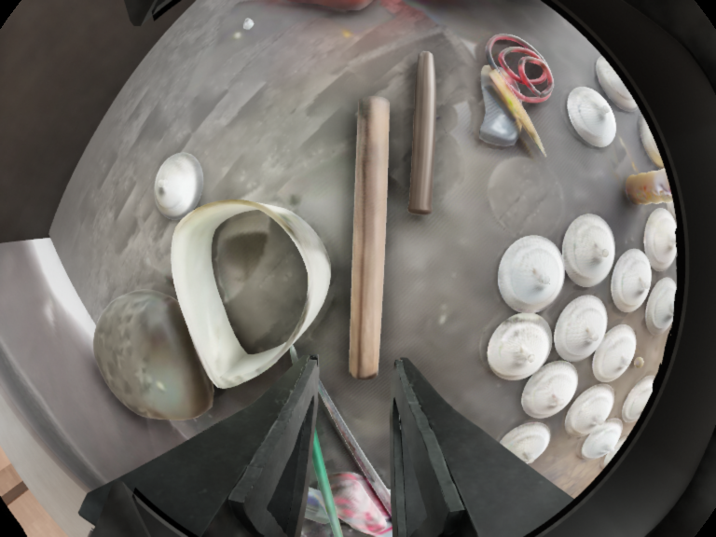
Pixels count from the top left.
Is the thick wooden stick at (366, 209) out past 0.2 metres from the camera? No
Please compare the slender rod at (421, 140) and the spot at pixel (294, 421) and say which is nearer to the camera. The spot at pixel (294, 421)
What's the distance from my viewpoint to the spot at pixel (663, 181) in metres? 0.066 metres
